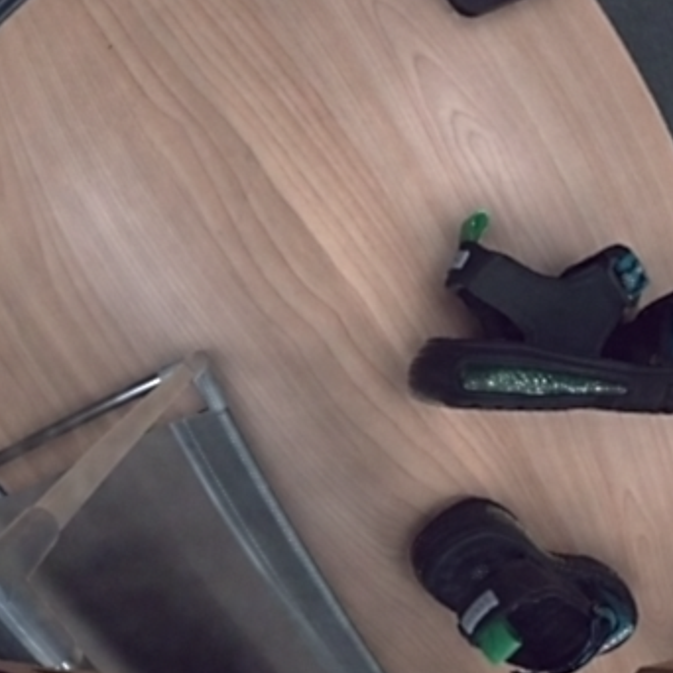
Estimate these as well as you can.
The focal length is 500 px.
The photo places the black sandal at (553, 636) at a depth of 28.5 cm.
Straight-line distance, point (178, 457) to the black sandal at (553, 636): 28.5 cm.
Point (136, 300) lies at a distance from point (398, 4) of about 21.2 cm.
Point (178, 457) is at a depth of 27.7 cm.
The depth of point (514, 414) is 27.3 cm.
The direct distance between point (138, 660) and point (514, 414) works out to 34.3 cm.
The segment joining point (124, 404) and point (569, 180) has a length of 27.6 cm.
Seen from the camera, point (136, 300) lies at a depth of 26.1 cm.
